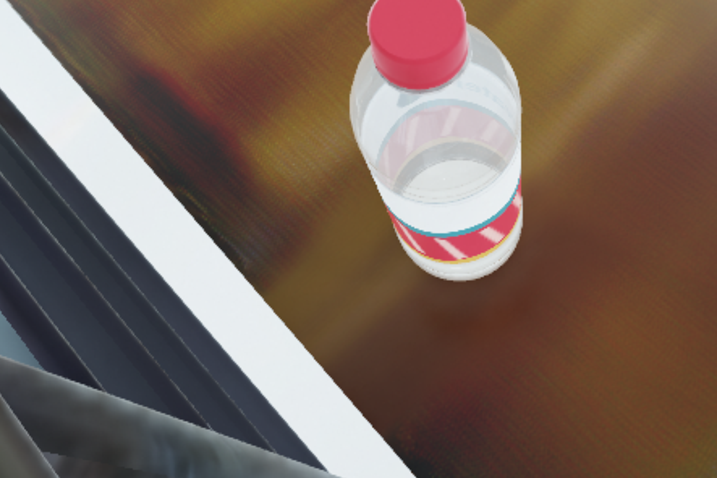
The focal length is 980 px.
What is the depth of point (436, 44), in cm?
30.1
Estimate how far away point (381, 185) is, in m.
0.39
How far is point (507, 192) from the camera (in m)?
0.40
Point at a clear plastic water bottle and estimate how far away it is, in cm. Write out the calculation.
Position in the image: (458, 221)
Opposite edges: (372, 174), (520, 139)
Span in the image = sqrt((520 - 372)**2 + (174 - 139)**2) = 152 px
Real span ~ 5.7 cm
Distance = focal length * real span / span in the image = 980 * 5.7 / 152 = 36.8 cm
